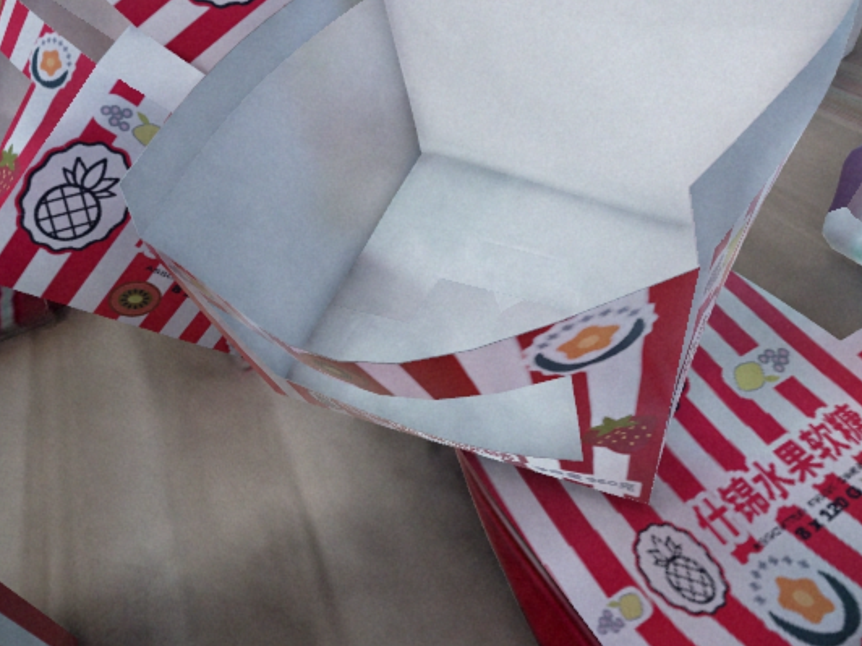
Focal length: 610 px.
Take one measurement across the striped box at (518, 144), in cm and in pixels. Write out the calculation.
True size ≈ 22.9 cm
Edge pixels: (226, 54), (754, 218)
Size in the image = √((754 − 226)² + (218 − 54)²) = 553 px
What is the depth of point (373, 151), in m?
0.39
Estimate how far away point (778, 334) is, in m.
0.36
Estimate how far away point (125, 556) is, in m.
0.37
